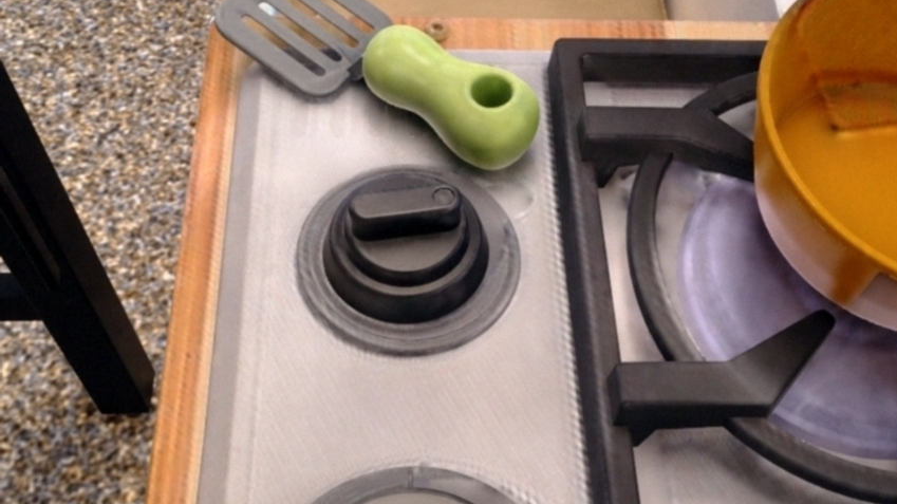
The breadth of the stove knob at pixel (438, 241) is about 36 mm.
